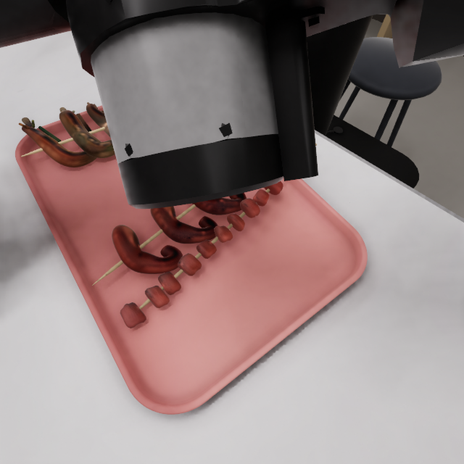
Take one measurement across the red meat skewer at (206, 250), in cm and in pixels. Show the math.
True span ~ 17.4 cm
Edges: (124, 323), (282, 184)
Apparent span = sqrt((282 - 124)**2 + (323 - 184)**2) = 210 px
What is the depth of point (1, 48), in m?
0.40
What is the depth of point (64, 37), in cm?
42.0
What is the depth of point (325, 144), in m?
0.33
